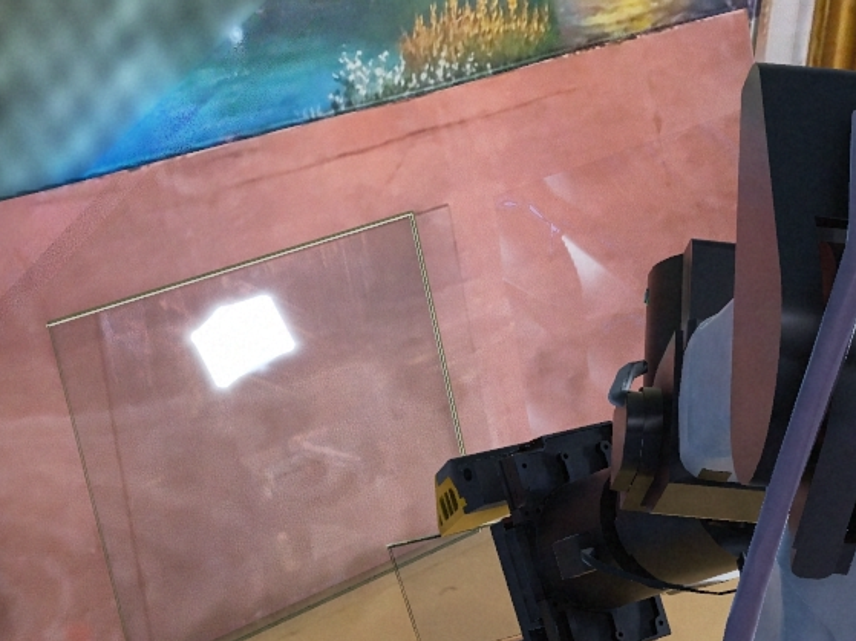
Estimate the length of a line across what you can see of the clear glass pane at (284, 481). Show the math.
True span ≈ 18.6 cm
Endpoints: (220, 269), (322, 604)
Span in the image = sqrt((322 - 220)^2 + (604 - 269)^2) = 350 px
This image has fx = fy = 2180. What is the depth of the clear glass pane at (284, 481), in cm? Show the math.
Distance from the camera = focal length * true span / span in the image = 2180 * 18.6 / 350 = 115.9 cm
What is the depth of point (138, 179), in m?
1.07
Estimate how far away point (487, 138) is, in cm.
124.3
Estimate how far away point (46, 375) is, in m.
1.04
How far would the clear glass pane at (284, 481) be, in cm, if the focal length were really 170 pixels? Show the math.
Distance from the camera = focal length * true span / span in the image = 170 * 18.6 / 350 = 9.0 cm
